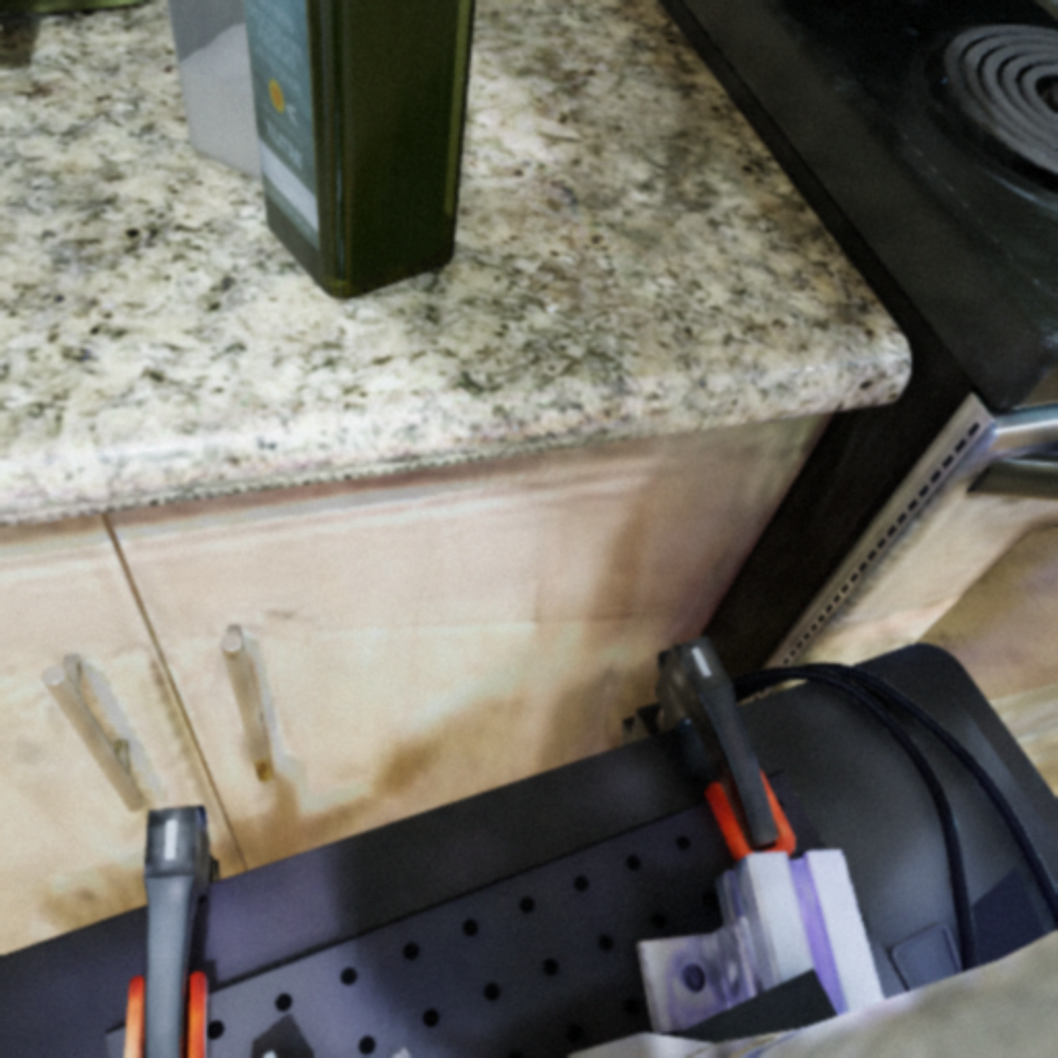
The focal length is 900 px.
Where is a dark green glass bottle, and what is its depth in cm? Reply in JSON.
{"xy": [341, 87], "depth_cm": 34.3}
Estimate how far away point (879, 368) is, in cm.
46.6
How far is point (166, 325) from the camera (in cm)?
40.4
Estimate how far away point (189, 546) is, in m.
0.475
